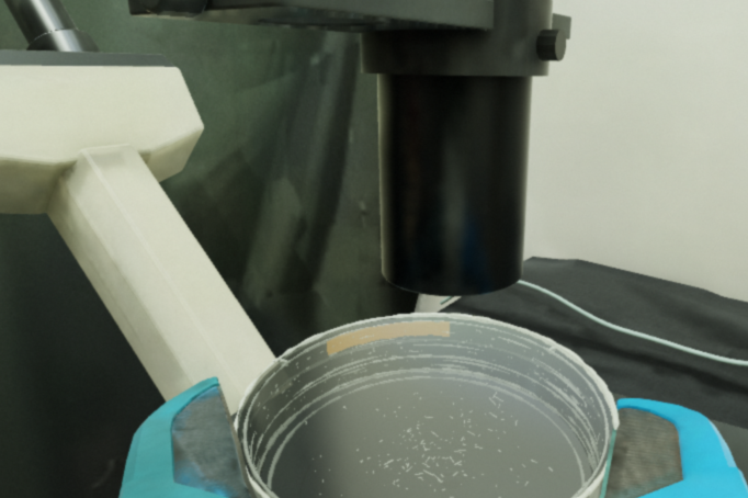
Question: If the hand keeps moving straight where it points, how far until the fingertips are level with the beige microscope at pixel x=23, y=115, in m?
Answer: 0.104m

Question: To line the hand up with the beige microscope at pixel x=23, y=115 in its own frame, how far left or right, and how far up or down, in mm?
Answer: 186mm to the left and 98mm up

